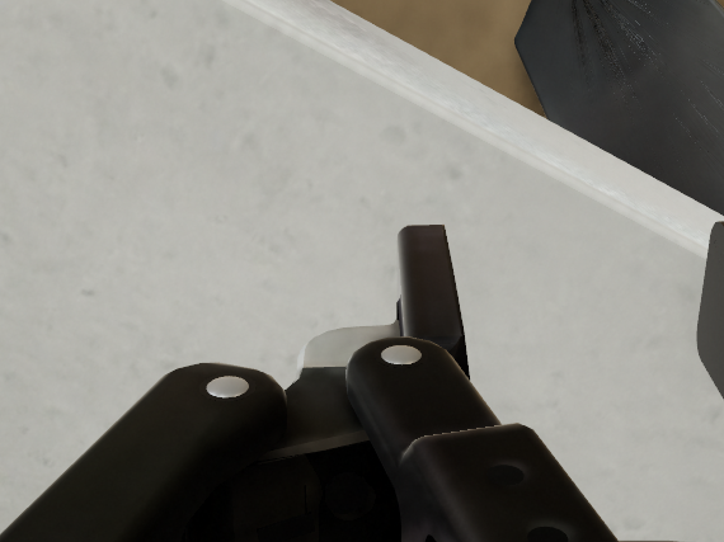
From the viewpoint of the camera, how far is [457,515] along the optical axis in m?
0.09

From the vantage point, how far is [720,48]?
1.222 feet

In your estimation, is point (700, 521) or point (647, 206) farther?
point (700, 521)

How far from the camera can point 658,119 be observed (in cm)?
39.0

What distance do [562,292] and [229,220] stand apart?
7.4cm

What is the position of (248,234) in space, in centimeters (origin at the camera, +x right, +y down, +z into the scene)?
(-2.4, -0.8, 24.3)

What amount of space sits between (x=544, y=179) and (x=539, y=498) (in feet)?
0.50

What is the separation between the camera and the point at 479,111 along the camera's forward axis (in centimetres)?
24.4

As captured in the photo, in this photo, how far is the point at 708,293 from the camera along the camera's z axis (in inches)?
6.49

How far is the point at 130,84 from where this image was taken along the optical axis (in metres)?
0.23

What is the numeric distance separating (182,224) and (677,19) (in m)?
0.21

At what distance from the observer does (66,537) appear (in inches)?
3.64

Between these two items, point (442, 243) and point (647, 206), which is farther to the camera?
point (647, 206)

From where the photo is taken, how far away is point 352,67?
22.6 cm

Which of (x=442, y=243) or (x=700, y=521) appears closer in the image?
(x=442, y=243)

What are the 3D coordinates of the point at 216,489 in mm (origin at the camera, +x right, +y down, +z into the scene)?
(-15, 22, 113)

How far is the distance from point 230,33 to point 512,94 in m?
0.22
